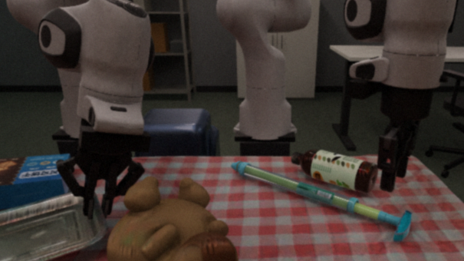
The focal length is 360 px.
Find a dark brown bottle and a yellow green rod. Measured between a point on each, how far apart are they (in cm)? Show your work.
Dark brown bottle: pixel (358, 171), depth ≈ 72.6 cm
Yellow green rod: pixel (258, 173), depth ≈ 77.6 cm
Gap across the image ≈ 20.5 cm
Depth gap = 77.6 - 72.6 = 5.0 cm
Total distance = √(gap across the image² + depth gap²) = √(20.5² + 5.0²) = 21.1 cm
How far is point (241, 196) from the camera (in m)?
0.734
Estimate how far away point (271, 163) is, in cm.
88.7
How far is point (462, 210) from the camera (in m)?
0.703
